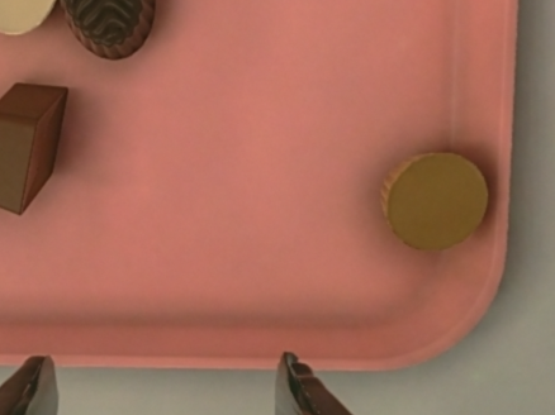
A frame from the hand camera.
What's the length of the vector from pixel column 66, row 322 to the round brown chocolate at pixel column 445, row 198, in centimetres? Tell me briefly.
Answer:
11.1 cm
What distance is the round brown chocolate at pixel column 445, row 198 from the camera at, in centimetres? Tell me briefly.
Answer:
Maybe 22.4 cm.
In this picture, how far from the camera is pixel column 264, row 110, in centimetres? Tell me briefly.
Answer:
Estimated at 23.5 cm.
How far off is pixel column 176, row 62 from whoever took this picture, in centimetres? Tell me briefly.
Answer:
Roughly 23.1 cm.
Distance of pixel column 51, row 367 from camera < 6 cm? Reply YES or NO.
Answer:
NO.
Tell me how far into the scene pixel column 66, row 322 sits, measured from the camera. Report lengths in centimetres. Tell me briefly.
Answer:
Around 23.5 cm.
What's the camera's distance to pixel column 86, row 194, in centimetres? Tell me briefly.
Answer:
23.3 cm.
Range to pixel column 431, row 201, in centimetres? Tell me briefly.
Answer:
I'd estimate 22.4 cm.
